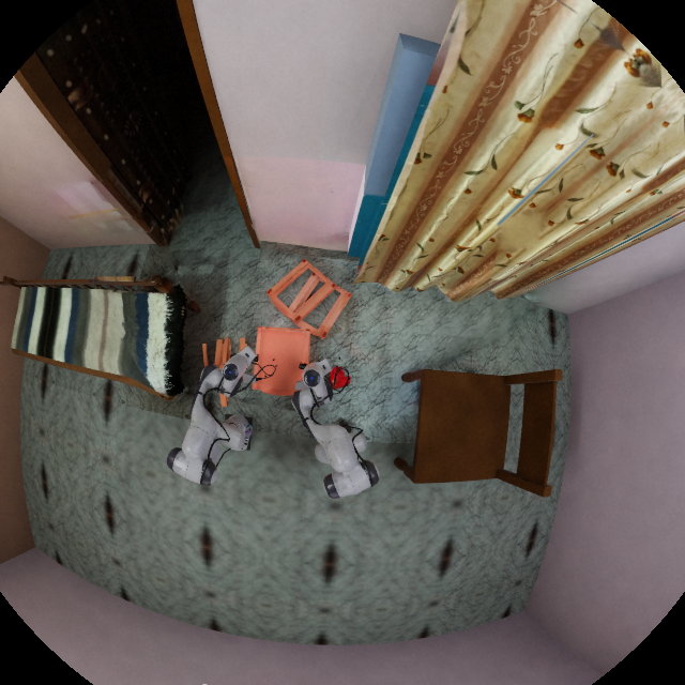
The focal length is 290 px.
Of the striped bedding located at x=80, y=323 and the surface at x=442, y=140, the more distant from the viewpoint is the striped bedding located at x=80, y=323.
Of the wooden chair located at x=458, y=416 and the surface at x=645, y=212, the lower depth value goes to the surface at x=645, y=212.
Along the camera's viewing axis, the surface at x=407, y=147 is 68.8 centimetres out.
